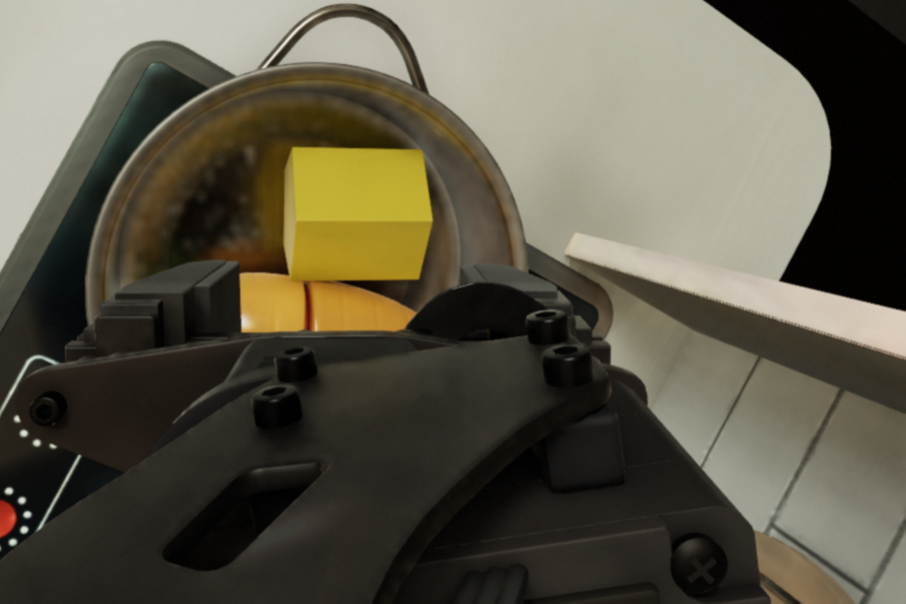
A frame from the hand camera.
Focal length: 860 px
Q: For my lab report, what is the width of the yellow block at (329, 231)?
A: 46mm
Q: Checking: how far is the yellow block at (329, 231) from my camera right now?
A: 248mm
